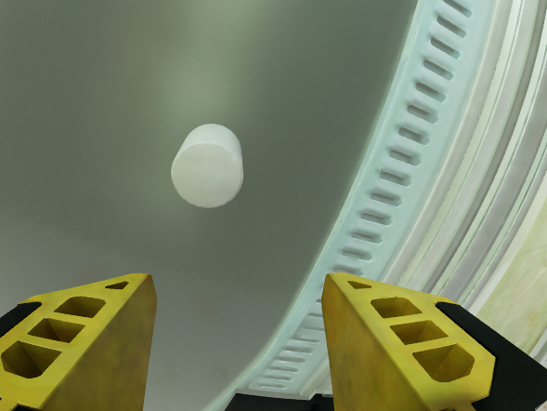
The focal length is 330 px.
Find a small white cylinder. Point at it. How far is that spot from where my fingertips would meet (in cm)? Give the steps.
Where the fingertips would meet: pixel (238, 290), depth: about 9.4 cm
Small white cylinder: pixel (218, 180), depth: about 10.8 cm
Ahead = object depth - fingertip depth = 10.8 - 9.4 = 1.4 cm
Right of the fingertips: about -0.7 cm
Down from the fingertips: about -3.3 cm
Straight-line distance = sqrt(ahead^2 + right^2 + down^2) = sqrt(1.4^2 + (-0.7)^2 + (-3.3)^2) = 3.7 cm
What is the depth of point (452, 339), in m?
0.048
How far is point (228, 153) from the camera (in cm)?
10.5
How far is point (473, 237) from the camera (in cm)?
15.6
